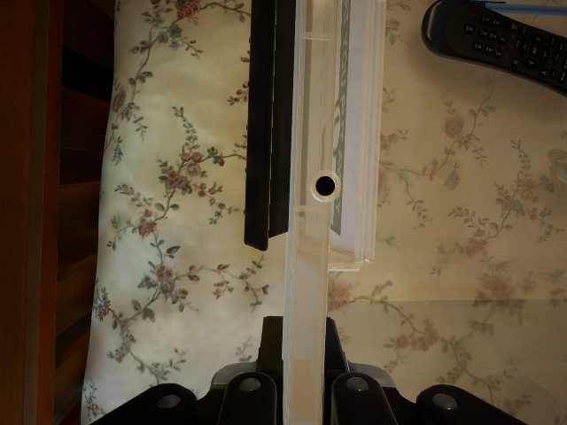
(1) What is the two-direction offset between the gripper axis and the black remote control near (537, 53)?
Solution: right 23.5 cm / up 16.0 cm
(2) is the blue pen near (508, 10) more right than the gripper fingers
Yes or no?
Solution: yes
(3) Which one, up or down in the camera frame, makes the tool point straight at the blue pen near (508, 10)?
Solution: up
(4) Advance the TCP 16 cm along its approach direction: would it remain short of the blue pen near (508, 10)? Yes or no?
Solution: yes
